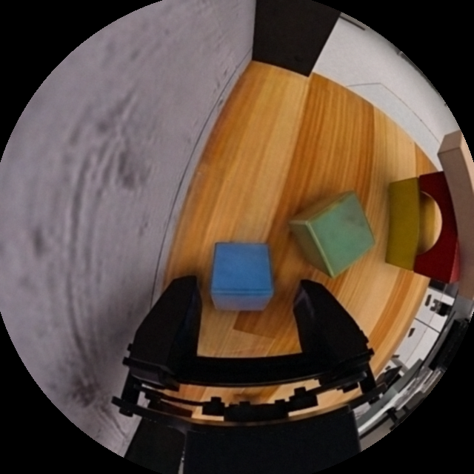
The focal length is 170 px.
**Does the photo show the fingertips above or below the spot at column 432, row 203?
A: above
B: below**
B: below

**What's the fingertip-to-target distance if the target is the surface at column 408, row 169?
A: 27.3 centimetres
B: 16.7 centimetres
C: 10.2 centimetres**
B: 16.7 centimetres

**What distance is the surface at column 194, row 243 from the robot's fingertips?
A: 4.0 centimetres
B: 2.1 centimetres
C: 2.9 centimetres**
A: 4.0 centimetres

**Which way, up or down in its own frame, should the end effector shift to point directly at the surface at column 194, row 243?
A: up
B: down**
A: up

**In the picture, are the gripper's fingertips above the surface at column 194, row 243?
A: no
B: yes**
A: no

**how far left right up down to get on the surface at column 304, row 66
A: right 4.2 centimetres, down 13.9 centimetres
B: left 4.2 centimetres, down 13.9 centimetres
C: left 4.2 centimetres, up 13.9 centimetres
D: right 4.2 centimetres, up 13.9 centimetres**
D: right 4.2 centimetres, up 13.9 centimetres

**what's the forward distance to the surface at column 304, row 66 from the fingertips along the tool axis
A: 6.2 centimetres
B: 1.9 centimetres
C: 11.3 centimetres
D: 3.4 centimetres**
A: 6.2 centimetres

